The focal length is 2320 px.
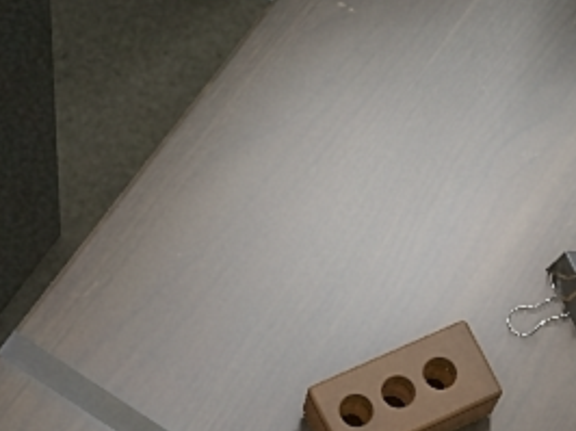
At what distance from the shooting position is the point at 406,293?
147.2cm

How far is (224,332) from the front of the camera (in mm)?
1453

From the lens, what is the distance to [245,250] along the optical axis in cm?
147.5

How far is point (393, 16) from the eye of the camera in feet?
5.071

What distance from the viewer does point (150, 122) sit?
96.94 inches

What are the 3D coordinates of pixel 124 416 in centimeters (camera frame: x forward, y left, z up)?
(142.7, 10.0, -12.4)

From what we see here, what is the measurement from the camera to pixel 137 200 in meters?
1.482

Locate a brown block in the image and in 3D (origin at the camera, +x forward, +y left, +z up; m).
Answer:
(403, 427), at (1.395, -0.070, -0.128)

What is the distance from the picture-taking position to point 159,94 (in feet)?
8.121

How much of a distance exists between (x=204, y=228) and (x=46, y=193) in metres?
0.804

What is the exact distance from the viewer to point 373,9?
60.88 inches

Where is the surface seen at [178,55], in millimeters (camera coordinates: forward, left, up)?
(2494, 116, 170)
